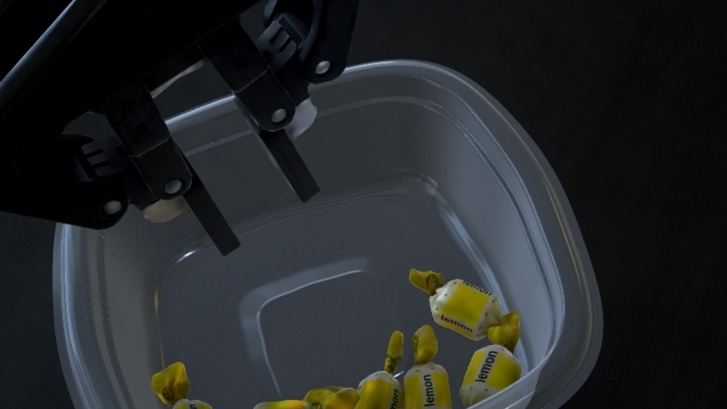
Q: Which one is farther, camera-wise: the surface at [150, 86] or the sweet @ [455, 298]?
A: The sweet @ [455, 298]
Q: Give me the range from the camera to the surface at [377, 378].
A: 39.5 cm
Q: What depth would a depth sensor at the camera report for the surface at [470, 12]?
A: 53.0 cm
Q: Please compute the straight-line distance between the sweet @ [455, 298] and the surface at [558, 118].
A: 11.1 cm
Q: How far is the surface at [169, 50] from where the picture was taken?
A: 16.7 cm
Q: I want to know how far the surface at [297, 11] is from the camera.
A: 32.2 cm
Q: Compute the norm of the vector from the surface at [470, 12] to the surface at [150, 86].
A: 26.8 cm
